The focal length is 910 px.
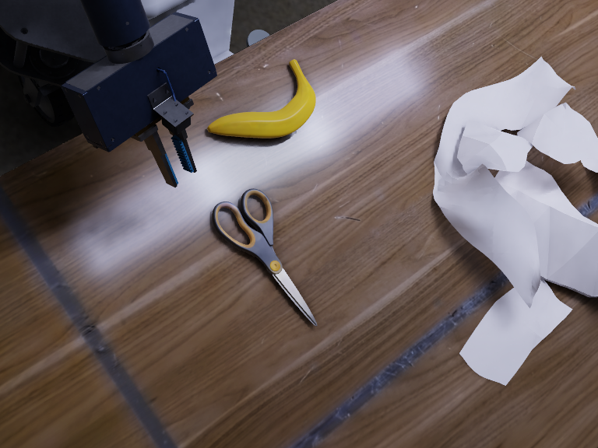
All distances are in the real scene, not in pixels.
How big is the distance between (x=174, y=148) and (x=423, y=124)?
1.241 feet

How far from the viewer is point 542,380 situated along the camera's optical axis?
4.223 ft

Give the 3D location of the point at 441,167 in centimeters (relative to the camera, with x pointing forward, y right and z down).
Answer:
(131.0, 20.5, -8.2)

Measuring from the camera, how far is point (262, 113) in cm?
120.6

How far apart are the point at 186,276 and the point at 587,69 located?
2.482 ft

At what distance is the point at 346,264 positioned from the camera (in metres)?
1.224

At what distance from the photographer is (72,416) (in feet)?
3.448

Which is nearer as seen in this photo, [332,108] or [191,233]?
[191,233]

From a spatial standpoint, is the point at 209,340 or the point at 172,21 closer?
the point at 172,21

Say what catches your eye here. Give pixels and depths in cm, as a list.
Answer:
- crumpled white paper (507,233): 124.7 cm
- yellow toy banana (304,103): 122.5 cm

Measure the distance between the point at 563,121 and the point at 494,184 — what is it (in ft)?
0.612

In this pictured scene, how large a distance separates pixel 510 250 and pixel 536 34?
1.314ft

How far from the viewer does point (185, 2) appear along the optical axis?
1.527 metres

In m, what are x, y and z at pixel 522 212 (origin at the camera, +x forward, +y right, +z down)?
(1.253, 0.309, -0.016)

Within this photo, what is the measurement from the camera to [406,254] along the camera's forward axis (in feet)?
4.136

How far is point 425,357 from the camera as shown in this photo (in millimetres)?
1231

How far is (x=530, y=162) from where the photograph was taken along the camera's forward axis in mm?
1377

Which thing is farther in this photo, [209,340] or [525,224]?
[525,224]
